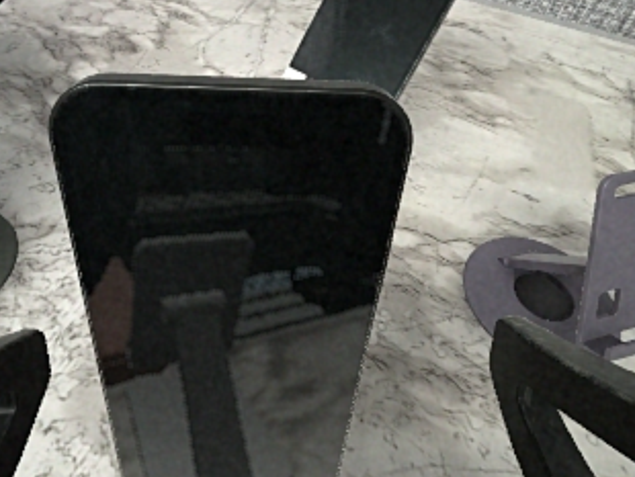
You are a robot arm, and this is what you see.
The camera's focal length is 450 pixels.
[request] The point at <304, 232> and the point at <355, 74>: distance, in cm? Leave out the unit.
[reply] 19.0
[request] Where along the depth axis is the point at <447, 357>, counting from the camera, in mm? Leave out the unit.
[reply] 254
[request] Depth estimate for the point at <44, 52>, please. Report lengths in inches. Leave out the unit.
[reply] 14.0
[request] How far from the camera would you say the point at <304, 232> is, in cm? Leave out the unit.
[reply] 9.8
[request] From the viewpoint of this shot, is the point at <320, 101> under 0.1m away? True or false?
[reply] true
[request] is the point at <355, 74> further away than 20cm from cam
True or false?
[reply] true
